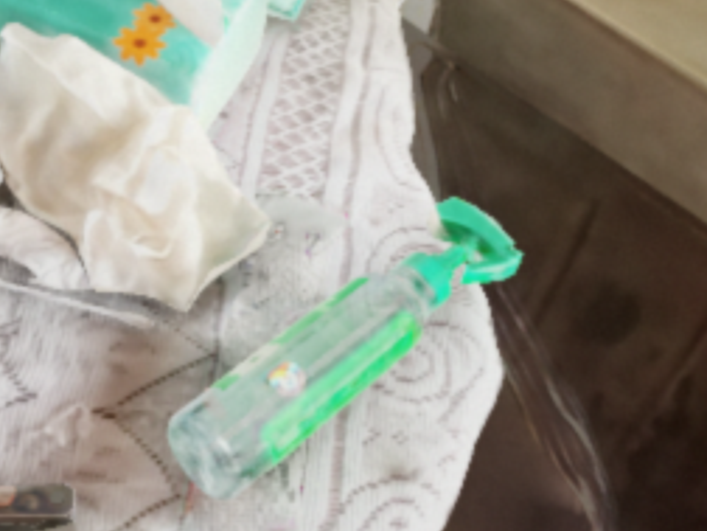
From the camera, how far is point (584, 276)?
0.957 meters

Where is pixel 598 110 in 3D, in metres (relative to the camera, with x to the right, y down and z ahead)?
(0.157, -0.099, 0.747)

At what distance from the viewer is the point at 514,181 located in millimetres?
952

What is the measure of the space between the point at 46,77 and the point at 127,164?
0.050 metres

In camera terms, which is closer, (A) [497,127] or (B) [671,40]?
(B) [671,40]

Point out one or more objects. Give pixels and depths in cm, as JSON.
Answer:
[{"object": "clear green bottle", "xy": [354, 349], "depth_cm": 43.9}, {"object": "crumpled white tissues", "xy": [124, 172], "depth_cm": 45.5}]

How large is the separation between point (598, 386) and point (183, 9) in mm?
628

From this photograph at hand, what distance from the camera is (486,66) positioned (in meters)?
0.789

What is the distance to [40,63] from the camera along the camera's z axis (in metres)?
0.464

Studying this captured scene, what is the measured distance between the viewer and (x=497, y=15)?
760 mm

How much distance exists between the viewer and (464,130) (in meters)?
0.959

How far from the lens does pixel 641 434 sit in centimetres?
101.1

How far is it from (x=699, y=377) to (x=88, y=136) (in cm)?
60.9

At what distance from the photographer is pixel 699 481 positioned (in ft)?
3.262

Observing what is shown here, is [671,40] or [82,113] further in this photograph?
[671,40]

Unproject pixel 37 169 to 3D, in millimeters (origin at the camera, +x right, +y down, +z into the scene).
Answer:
(-126, -38, 477)

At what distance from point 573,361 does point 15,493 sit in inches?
27.10
